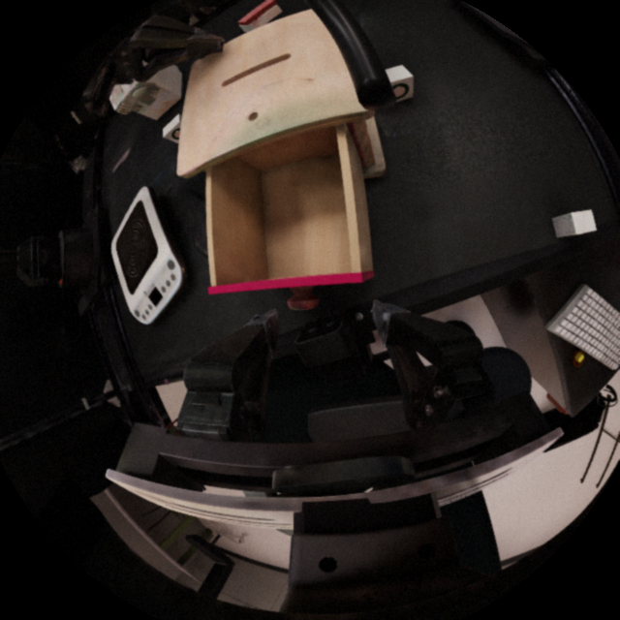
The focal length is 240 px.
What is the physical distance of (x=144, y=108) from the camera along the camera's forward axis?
0.766 feet

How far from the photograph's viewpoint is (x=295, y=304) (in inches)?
6.82

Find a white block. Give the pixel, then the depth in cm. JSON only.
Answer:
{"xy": [562, 225], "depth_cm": 12.4}

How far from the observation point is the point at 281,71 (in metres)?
0.10

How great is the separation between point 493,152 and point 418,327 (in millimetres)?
223

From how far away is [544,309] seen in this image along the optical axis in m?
0.34

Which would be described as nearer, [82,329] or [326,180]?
[326,180]

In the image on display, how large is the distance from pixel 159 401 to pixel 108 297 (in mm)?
366

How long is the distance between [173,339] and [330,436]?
0.30 m

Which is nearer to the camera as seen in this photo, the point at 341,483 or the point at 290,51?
the point at 341,483

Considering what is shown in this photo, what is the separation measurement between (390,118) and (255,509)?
0.955ft

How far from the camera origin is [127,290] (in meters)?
0.31

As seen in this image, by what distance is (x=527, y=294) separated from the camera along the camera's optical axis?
15.49 inches

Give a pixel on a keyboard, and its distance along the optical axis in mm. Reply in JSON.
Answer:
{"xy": [569, 320], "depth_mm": 297}

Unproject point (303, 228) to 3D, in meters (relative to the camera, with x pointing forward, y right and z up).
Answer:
(0.214, -0.006, 0.077)

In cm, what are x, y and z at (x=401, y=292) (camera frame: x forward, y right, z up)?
(21.5, 8.8, 1.7)

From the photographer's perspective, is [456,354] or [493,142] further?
[493,142]

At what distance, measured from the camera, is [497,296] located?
0.61 meters

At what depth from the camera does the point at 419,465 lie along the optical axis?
0.226ft
